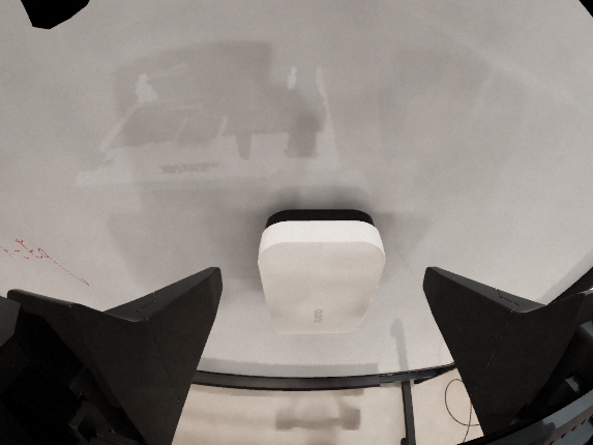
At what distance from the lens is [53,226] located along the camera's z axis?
0.15 m

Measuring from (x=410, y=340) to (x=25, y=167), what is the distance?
1.453ft

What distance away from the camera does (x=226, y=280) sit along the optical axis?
198 millimetres

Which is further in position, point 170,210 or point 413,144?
point 170,210

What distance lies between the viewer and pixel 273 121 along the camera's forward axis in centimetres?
10.1

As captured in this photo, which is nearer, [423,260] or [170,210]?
[170,210]

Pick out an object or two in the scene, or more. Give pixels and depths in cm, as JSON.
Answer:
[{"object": "whiteboard eraser", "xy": [319, 246], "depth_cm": 11.9}]

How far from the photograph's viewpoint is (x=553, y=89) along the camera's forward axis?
73 mm

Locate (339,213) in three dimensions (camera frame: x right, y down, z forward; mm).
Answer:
(21, -4, 131)

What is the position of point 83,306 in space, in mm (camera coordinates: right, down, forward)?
(-39, 15, 38)

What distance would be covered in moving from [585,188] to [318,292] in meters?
0.20

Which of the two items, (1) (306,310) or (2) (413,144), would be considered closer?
(2) (413,144)

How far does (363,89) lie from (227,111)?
0.05 meters

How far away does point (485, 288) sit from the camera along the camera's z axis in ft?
0.25

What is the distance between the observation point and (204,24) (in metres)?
0.07

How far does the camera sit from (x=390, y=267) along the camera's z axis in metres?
0.18

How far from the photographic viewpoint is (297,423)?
827 millimetres

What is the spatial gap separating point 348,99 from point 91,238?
189 mm
